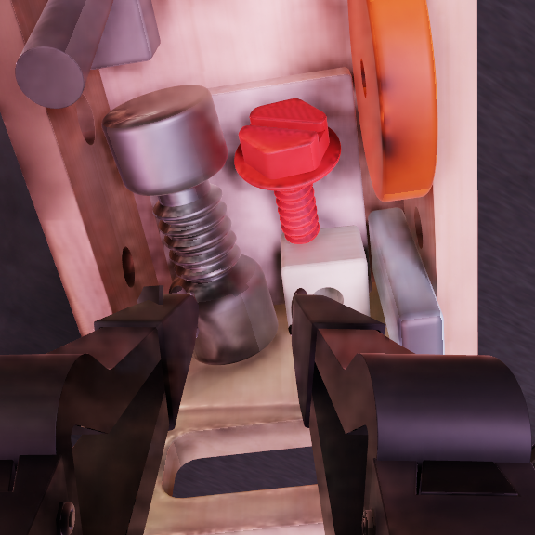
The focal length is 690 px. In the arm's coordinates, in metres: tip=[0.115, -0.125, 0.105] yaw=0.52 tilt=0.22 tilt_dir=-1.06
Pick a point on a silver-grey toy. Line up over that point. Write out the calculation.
Silver-grey toy: at (231, 300)
Where the gripper would land: (252, 168)
Error right in the picture ≈ -0.007 m
Error up in the picture ≈ -0.034 m
Picture right, in the arm's axes = (cos(yaw), sin(yaw)) = (cos(0.52), sin(0.52)) = (0.868, 0.497)
Picture up, in the arm's axes = (-sin(yaw), cos(yaw)) = (-0.497, 0.868)
Move = error right · picture right + error up · picture up = -0.007 · (0.868, 0.497) + (-0.034) · (-0.497, 0.868) = (0.011, -0.033) m
Goal = tip + move = (0.115, -0.125) + (0.011, -0.033) = (0.126, -0.158) m
Distance to move = √(0.011² + (-0.033)²) = 0.035 m
Lined up before moving (within 0.02 m)? 0.035 ≥ 0.02, so no
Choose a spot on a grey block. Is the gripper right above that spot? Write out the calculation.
Grey block: at (403, 264)
Where the gripper would land: (252, 168)
Error right in the picture ≈ 0.049 m
Error up in the picture ≈ -0.019 m
Picture right, in the arm's axes = (cos(yaw), sin(yaw)) = (cos(0.52), sin(0.52)) = (0.868, 0.497)
Picture up, in the arm's axes = (-sin(yaw), cos(yaw)) = (-0.497, 0.868)
Move = error right · picture right + error up · picture up = 0.049 · (0.868, 0.497) + (-0.019) · (-0.497, 0.868) = (0.052, 0.008) m
Goal = tip + move = (0.115, -0.125) + (0.052, 0.008) = (0.167, -0.117) m
Distance to move = √(0.052² + 0.008²) = 0.053 m
Lined up (within 0.02 m)? 0.053 ≥ 0.02, so no
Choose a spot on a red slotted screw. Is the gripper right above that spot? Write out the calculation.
Red slotted screw: at (273, 161)
Where the gripper would land: (252, 168)
Error right in the picture ≈ 0.008 m
Error up in the picture ≈ 0.015 m
Picture right, in the arm's axes = (cos(yaw), sin(yaw)) = (cos(0.52), sin(0.52)) = (0.868, 0.497)
Picture up, in the arm's axes = (-sin(yaw), cos(yaw)) = (-0.497, 0.868)
Move = error right · picture right + error up · picture up = 0.008 · (0.868, 0.497) + 0.015 · (-0.497, 0.868) = (-0.001, 0.017) m
Goal = tip + move = (0.115, -0.125) + (-0.001, 0.017) = (0.114, -0.108) m
Distance to move = √((-0.001)² + 0.017²) = 0.017 m
Lined up (within 0.02 m)? 0.017 < 0.02, so yes
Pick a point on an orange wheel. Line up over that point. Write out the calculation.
Orange wheel: at (399, 79)
Where the gripper would land: (252, 168)
Error right in the picture ≈ 0.037 m
Error up in the picture ≈ 0.048 m
Picture right, in the arm's axes = (cos(yaw), sin(yaw)) = (cos(0.52), sin(0.52)) = (0.868, 0.497)
Picture up, in the arm's axes = (-sin(yaw), cos(yaw)) = (-0.497, 0.868)
Move = error right · picture right + error up · picture up = 0.037 · (0.868, 0.497) + 0.048 · (-0.497, 0.868) = (0.008, 0.060) m
Goal = tip + move = (0.115, -0.125) + (0.008, 0.060) = (0.123, -0.065) m
Distance to move = √(0.008² + 0.060²) = 0.061 m
Lined up before moving (within 0.02 m)? 0.061 ≥ 0.02, so no
